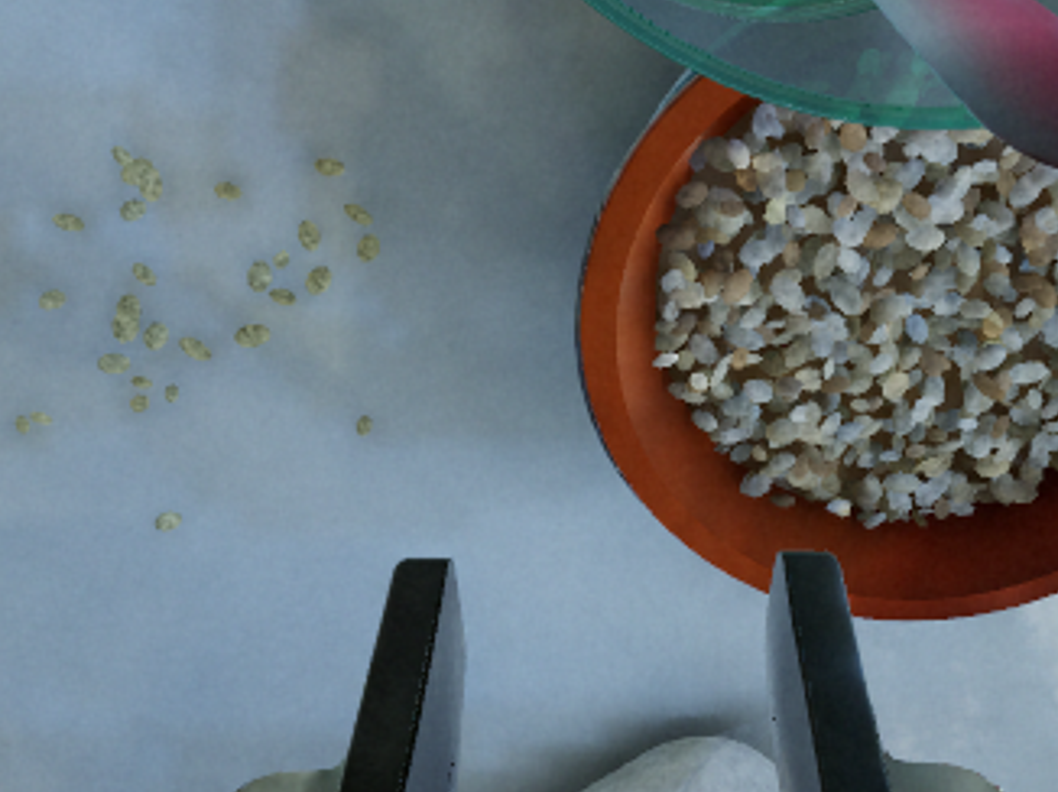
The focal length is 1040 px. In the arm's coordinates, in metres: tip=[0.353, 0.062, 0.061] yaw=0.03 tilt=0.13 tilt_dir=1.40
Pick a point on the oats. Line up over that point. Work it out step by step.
Oats: pixel (894, 267)
Going straight down, the gripper lands at: (606, 403)
Error right in the image ≈ 0.050 m
Error up in the image ≈ 0.017 m
Image right, in the arm's axes = (cos(yaw), sin(yaw)) = (cos(0.03), sin(0.03)) = (1.000, 0.030)
Image up, in the arm's axes = (-sin(yaw), cos(yaw)) = (-0.030, 1.000)
Move = error right × image right + error up × image up = 0.050 × (1.000, 0.030) + 0.017 × (-0.030, 1.000) = (0.049, 0.019) m
Goal = tip + move = (0.353, 0.062) + (0.049, 0.019) = (0.402, 0.081) m
Length of the move = √(0.049² + 0.019²) = 0.053 m
Already lined up (within 0.02 m)? 0.053 ≥ 0.02, so no
